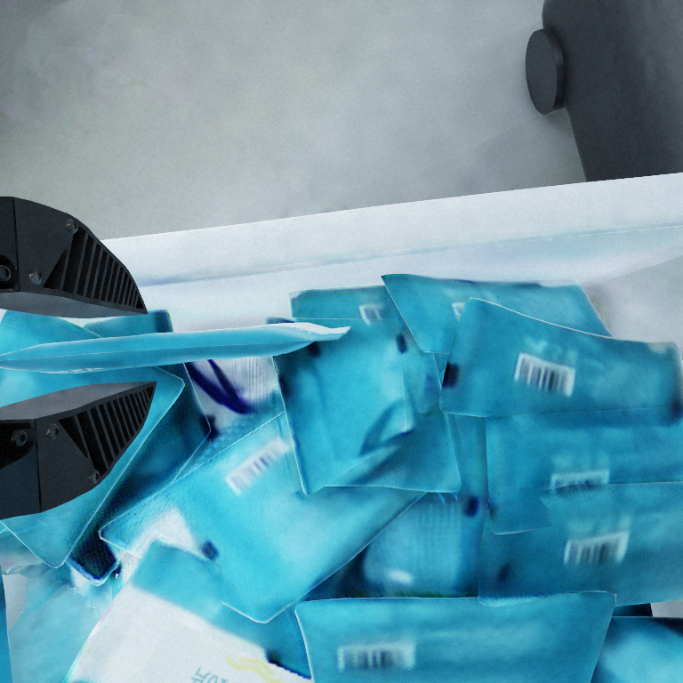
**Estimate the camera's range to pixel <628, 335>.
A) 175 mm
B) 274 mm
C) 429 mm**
B)

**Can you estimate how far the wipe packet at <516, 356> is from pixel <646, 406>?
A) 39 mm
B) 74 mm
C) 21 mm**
B)

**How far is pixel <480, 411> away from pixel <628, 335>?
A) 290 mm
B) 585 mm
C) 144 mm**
C)

